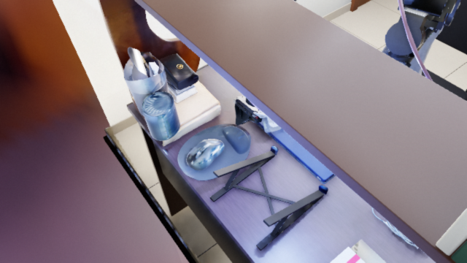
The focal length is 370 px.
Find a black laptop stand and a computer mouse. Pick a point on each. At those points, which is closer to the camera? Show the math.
Black laptop stand: pixel (276, 218), depth ≈ 86.6 cm
Computer mouse: pixel (200, 161), depth ≈ 105.9 cm
Compare the depths: 86.6 < 105.9
Closer to the camera: black laptop stand
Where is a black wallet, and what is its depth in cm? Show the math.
Location: (169, 63)
Edges: (169, 79), (186, 63)
Span in the image = √((186 − 169)² + (79 − 63)²) = 23 px
Actual span ≈ 7.3 cm
Distance from the camera = focal length × actual span ÷ span in the image = 370 × 7.3 ÷ 23 = 117.4 cm
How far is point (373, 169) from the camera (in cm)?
44.5
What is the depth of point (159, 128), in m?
1.045
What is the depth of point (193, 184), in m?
1.045
